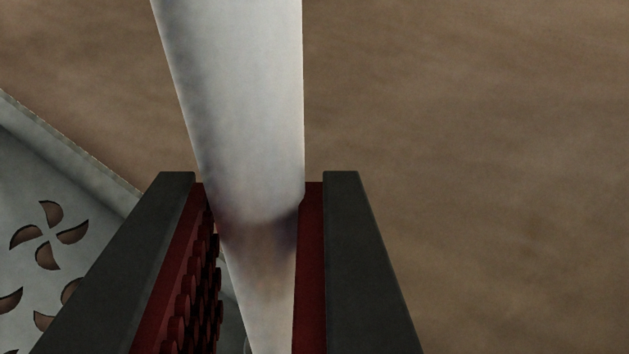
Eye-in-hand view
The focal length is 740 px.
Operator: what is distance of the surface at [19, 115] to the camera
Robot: The camera is 19.7 centimetres from the surface at [19, 115].
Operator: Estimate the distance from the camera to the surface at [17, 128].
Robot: 20.9 centimetres or so.
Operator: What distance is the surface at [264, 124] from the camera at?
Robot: The depth is 6.8 centimetres.
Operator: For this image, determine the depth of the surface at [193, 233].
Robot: Its depth is about 8.4 centimetres.
